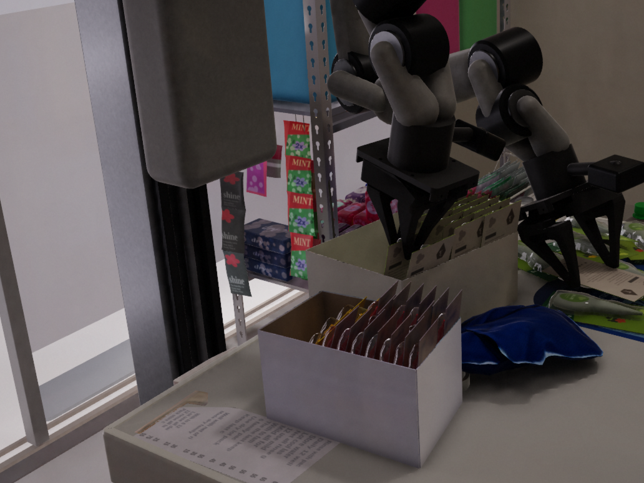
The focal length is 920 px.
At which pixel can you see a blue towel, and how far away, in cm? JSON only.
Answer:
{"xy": [503, 346], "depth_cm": 81.6}

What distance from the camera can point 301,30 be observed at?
7.164 feet

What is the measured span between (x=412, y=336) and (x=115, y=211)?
0.704 metres

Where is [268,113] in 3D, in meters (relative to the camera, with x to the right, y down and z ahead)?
(-0.071, -0.167, 1.204)

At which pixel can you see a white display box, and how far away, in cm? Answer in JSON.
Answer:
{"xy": [406, 420], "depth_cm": 72.1}

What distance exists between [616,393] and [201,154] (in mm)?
571

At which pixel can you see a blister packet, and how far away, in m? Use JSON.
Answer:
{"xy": [419, 353], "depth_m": 0.698}

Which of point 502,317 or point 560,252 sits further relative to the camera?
point 560,252

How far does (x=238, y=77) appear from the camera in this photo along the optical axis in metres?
1.151

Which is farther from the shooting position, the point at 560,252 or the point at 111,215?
the point at 111,215

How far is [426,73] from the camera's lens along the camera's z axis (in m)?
0.811

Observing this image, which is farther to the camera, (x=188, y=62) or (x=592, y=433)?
(x=188, y=62)

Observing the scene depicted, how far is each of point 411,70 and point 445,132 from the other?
0.064 meters

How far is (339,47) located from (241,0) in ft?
0.512

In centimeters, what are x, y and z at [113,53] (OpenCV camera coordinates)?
(-26.9, -24.3, 119.4)

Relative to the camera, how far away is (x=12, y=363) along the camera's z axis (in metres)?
2.243

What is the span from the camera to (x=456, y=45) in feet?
8.633

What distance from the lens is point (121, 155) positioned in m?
1.254

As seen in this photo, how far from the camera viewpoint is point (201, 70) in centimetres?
110.4

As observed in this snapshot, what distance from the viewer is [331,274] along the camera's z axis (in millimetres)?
936
